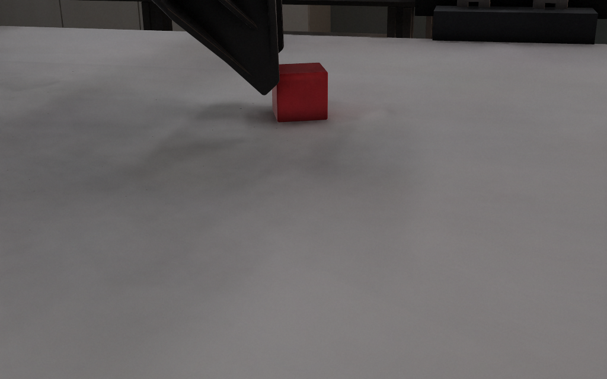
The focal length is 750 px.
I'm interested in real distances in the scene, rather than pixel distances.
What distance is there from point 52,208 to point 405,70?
32.3 cm

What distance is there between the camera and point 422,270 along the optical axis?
25.9 centimetres

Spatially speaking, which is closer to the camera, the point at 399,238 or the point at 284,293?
the point at 284,293

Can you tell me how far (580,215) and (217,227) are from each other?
0.15 metres

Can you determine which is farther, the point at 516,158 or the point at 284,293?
the point at 516,158

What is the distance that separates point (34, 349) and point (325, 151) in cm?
20.1

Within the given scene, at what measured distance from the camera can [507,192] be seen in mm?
327

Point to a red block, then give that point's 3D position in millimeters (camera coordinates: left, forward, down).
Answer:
(310, 89), at (-4, 431, -58)

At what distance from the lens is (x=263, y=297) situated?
243 mm

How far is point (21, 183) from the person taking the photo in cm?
34.6

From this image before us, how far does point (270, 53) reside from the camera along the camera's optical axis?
15.59 inches

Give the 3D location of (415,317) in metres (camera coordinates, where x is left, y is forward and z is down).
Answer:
(-0.034, 0.230, 0.039)

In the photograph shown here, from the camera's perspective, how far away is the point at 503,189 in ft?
1.08

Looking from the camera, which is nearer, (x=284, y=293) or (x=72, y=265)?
(x=284, y=293)

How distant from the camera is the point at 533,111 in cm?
45.0

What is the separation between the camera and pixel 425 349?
0.701 feet

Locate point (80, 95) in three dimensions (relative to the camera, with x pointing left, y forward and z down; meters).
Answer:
(0.151, 0.505, -0.063)

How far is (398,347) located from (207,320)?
0.193 feet
